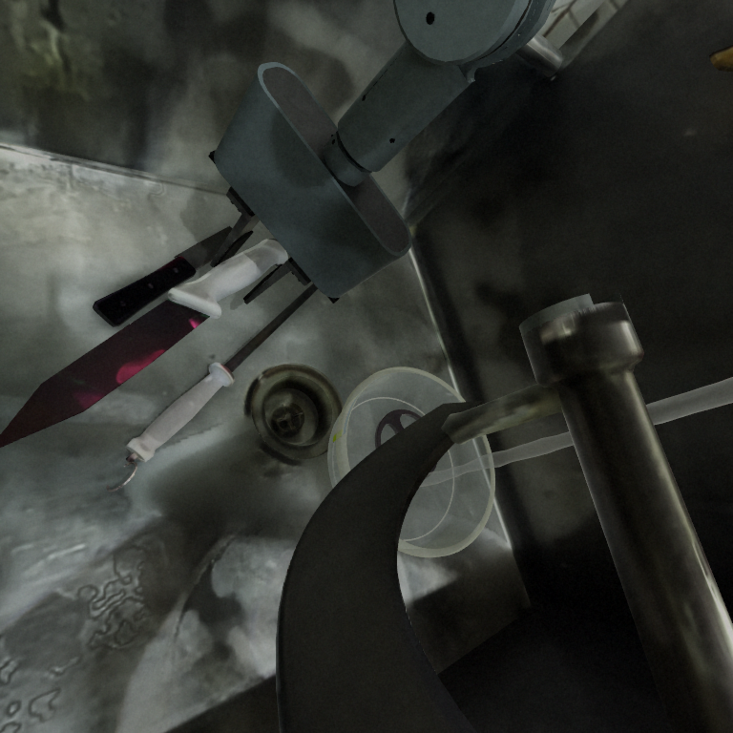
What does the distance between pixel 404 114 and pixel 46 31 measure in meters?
0.329

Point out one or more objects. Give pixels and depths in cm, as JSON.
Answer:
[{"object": "white handled knife", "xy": [131, 354], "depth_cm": 31.9}, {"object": "drain", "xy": [295, 392], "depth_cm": 51.9}, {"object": "black handled knife", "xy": [181, 272], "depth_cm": 43.8}, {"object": "metal spiral mixer blade", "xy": [330, 627], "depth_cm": 12.1}, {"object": "honing steel", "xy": [147, 448], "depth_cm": 34.8}, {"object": "dark wheel plate", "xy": [389, 417], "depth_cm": 52.4}]

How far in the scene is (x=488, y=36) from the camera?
14.7 centimetres

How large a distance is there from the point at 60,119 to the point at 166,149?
0.097 m

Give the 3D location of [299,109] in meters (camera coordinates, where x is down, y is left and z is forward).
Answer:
(-0.181, 0.047, 0.274)

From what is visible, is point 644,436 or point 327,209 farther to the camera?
point 327,209

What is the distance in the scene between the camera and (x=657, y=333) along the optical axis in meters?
0.415

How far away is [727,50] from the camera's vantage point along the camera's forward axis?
32.1cm

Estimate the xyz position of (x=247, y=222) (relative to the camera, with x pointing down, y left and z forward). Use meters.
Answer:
(-0.127, 0.105, 0.345)

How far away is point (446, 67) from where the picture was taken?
0.211 m

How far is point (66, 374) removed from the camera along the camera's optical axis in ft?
0.953

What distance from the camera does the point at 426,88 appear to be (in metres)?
0.220

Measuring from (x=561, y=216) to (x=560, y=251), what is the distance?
1.73 inches

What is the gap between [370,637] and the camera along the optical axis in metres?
0.117

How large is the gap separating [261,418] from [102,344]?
0.181 m

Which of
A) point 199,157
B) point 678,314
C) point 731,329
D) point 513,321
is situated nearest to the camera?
point 731,329

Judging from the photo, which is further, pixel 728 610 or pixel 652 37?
pixel 652 37

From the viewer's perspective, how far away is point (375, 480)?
0.212 metres
